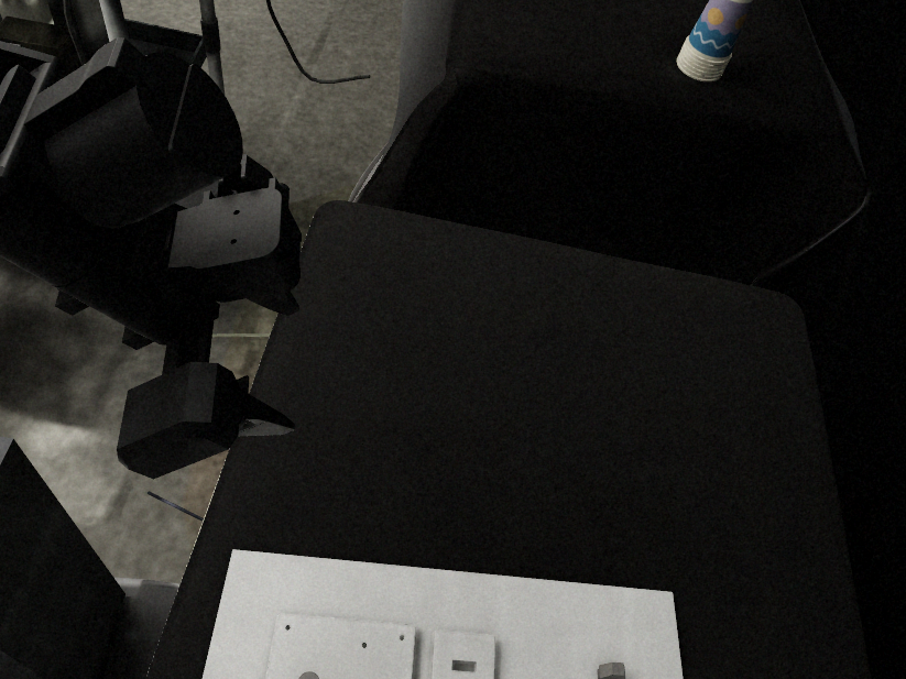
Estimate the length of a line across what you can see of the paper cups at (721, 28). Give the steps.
True span: about 6.4 cm
Opposite edges: (699, 17), (738, 37)
Apparent span = sqrt((738 - 699)^2 + (37 - 17)^2) = 44 px
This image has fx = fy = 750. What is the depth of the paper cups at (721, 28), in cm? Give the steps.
Depth = focal length * true span / apparent span = 750 * 6.4 / 44 = 109.1 cm
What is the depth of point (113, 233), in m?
0.353
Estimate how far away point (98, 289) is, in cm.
36.1
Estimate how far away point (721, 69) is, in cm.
114.5
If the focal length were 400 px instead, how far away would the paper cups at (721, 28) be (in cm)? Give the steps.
Depth = focal length * true span / apparent span = 400 * 6.4 / 44 = 58.2 cm
